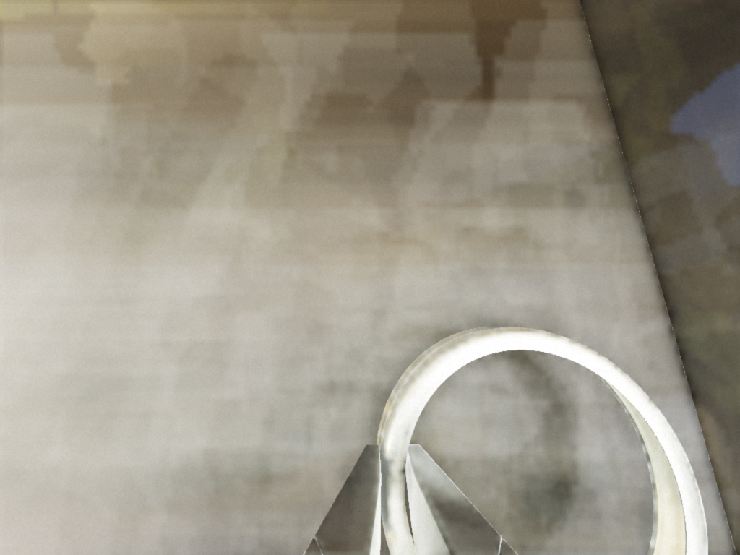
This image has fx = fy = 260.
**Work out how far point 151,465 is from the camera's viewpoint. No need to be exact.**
It's 11 centimeters away.

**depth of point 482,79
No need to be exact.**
The camera is 16 centimeters from point 482,79.

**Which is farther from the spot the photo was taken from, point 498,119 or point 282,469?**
Point 498,119 is deeper.

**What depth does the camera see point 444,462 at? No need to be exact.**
The depth is 10 centimeters.

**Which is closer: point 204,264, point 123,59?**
Point 204,264, it seems.

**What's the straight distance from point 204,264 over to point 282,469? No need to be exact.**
Around 10 centimeters.

